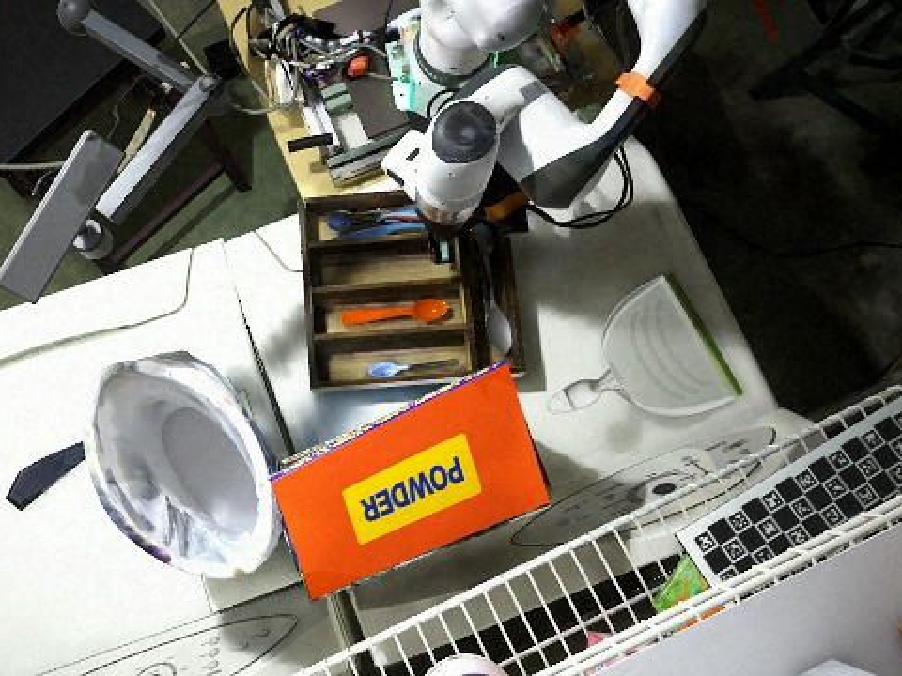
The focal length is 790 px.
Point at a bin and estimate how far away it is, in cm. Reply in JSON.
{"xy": [162, 474], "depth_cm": 106.3}
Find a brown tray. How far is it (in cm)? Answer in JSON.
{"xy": [348, 352], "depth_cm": 117.5}
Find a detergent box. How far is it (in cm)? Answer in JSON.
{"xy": [373, 500], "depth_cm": 84.2}
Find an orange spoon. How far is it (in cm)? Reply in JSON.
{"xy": [435, 310], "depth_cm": 117.7}
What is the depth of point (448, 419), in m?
0.843
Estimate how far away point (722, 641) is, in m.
0.446
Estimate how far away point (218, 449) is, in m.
1.131
